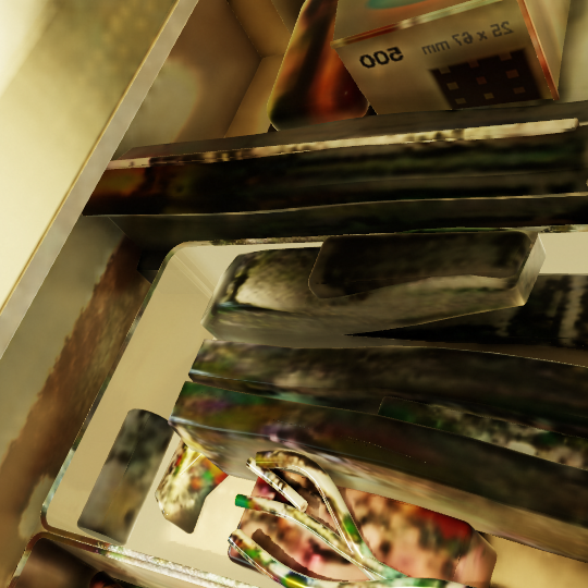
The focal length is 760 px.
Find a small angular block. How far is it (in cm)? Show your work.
Location: (175, 495)
Opposite edges: (166, 519), (205, 456)
Size in the image = √((205 − 166)² + (519 − 456)²) = 74 px
Real size ≈ 3.2 cm
Depth = focal length × real size ÷ size in the image = 760 × 3.2 ÷ 74 = 32.9 cm
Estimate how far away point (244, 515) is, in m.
0.292
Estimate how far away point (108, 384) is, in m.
0.349
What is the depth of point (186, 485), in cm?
33.7
